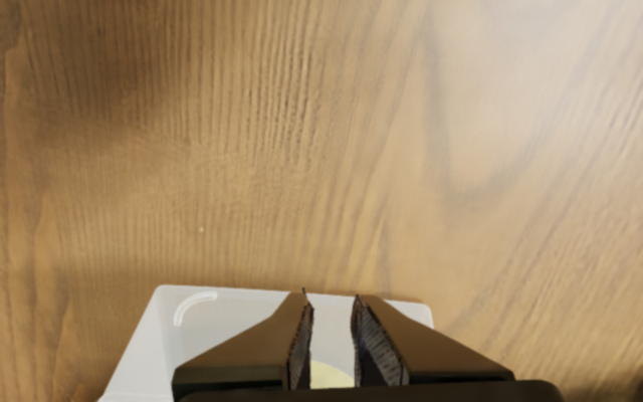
Input: What's the gripper-frame vertical offset between the gripper's line and point (616,326)? Give it in mm. Digits only. Use signs: + is down.
Output: +105
Input: Which way is point (615,16) from the hand, and how far along each of the hand's axes? Give it in mm. Digits only. Use signs: + is right and down and forward.
Output: +121, -74, +110
Input: Relative to my fingertips, how far to the side is point (616,326)? Give it in mm. Digits only. Use signs: + is right.
Output: +168
Input: Check whether point (111,300) sits less than 180 mm away from the jaw tips. (yes/no)
Output: No.
